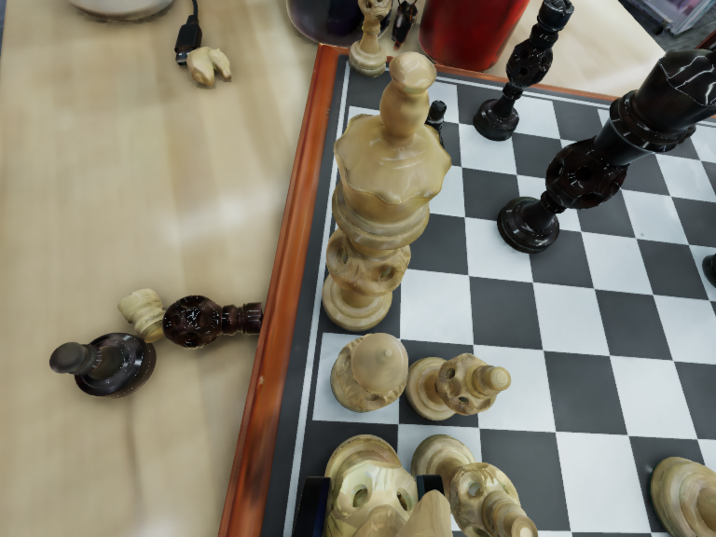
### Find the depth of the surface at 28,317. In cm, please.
About 17.3cm.

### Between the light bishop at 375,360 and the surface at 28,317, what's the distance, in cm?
Roughly 19.9cm in a straight line.

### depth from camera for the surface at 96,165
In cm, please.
It's roughly 21.0cm from the lens.

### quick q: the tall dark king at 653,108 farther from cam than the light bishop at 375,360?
yes

